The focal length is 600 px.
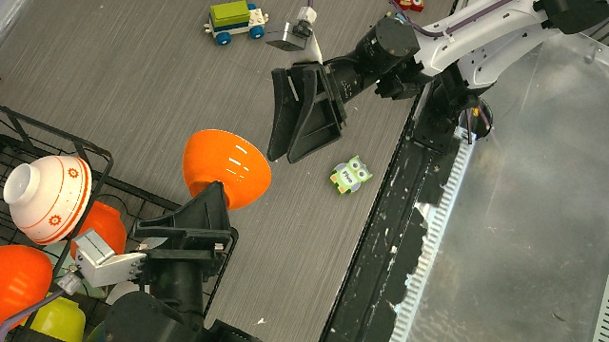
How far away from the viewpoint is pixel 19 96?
101.1 centimetres

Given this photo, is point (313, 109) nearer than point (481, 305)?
Yes

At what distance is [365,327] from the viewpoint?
3.325 feet

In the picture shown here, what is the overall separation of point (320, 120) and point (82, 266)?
13.32 inches

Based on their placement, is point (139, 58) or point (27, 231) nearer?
point (27, 231)

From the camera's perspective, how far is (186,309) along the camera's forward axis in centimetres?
61.8

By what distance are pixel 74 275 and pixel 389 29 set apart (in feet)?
1.574

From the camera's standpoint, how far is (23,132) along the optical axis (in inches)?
33.03

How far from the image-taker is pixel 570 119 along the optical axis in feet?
3.961

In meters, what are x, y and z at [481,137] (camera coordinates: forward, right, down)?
(1.164, 0.341, -0.065)

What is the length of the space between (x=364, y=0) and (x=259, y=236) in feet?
1.706

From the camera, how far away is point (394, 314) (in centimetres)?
102.5

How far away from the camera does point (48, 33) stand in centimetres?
105.1

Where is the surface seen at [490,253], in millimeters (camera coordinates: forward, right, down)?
(1093, 338, 149)

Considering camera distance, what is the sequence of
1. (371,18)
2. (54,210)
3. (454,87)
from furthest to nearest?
1. (371,18)
2. (454,87)
3. (54,210)

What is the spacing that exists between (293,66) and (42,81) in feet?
1.624

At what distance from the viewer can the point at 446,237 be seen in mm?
1085
